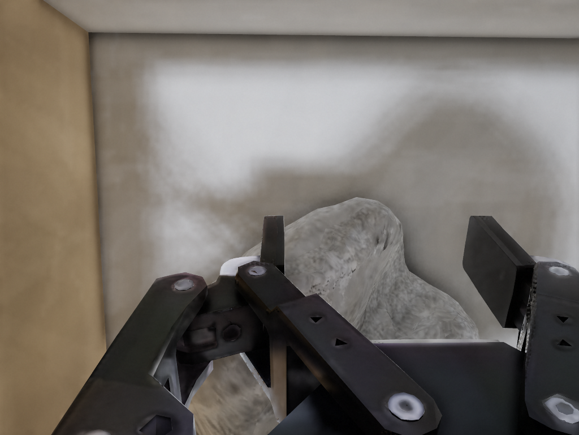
To point right at the surface at 231,84, I need to shift 5.9 cm to the left and 4.5 cm up.
To grasp the surface at 397,20, the jaws have to slide right.
In this image, the surface at 571,59 sits on the gripper's right.
Measured along the approach axis, the fingertips are short of the surface at 571,59 by 8.6 cm.
